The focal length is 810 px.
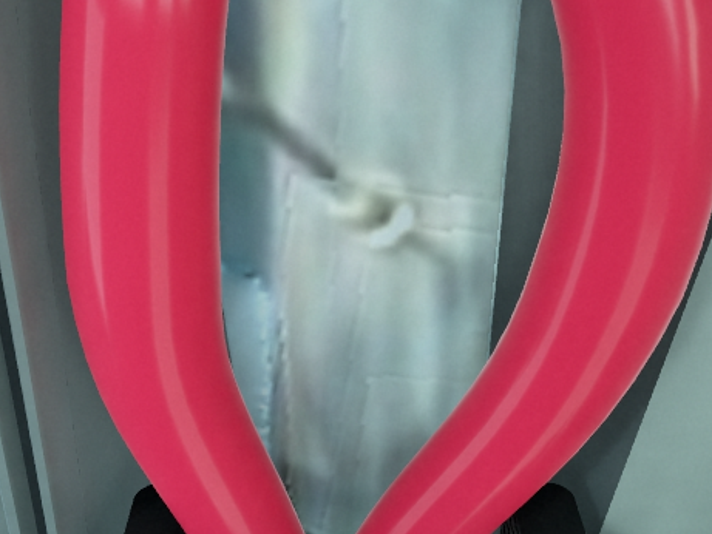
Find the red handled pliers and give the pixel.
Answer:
(658, 54)

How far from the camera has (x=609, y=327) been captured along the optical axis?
0.07 m

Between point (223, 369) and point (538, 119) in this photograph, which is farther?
point (538, 119)

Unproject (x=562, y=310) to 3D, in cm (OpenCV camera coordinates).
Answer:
(1.8, 0.4, 7.0)

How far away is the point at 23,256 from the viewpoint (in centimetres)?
7.0

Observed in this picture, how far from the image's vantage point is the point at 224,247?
0.308 ft

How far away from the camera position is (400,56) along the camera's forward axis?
0.08 m

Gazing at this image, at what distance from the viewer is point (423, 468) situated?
85mm

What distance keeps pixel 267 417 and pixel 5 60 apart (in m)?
0.06

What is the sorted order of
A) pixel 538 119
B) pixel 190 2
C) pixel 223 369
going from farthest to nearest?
pixel 538 119 → pixel 223 369 → pixel 190 2

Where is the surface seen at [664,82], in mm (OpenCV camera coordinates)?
(22, -13, 57)

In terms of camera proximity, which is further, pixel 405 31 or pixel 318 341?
pixel 318 341

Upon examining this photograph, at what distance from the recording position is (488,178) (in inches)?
3.53

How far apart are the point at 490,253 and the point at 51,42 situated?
2.06 inches

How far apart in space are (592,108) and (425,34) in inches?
1.01

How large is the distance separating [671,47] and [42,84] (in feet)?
0.16

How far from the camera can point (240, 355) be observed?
0.10m

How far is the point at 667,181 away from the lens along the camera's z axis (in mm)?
62
